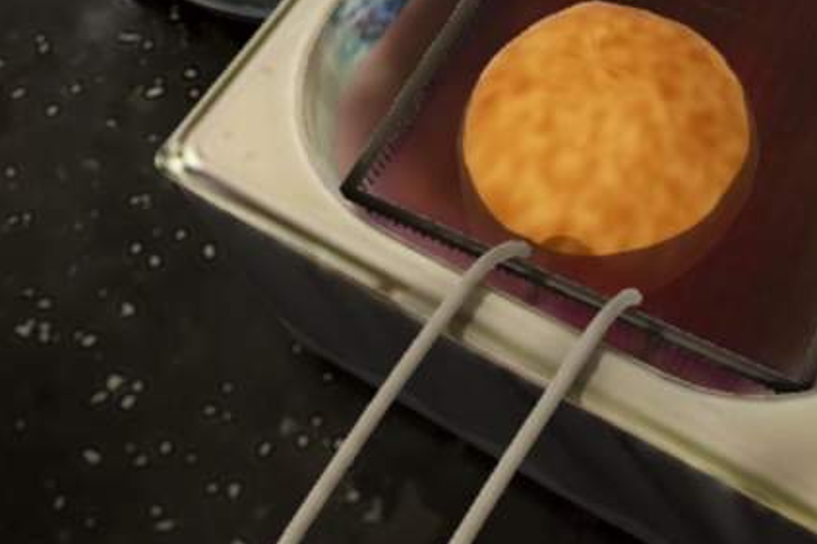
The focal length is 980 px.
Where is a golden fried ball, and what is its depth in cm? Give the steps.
Position in the image: (641, 163)
Edge pixels: (478, 192), (727, 67)
Size in pixels = √((727 − 478)² + (192 − 67)²) = 279 px
Actual size ≈ 7.0 cm
Depth = focal length × actual size / size in pixels = 980 × 7.0 / 279 = 24.6 cm
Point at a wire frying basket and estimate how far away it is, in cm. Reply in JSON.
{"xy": [399, 374], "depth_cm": 19.5}
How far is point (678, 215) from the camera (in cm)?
23.5
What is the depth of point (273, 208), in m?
0.219
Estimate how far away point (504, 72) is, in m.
0.241
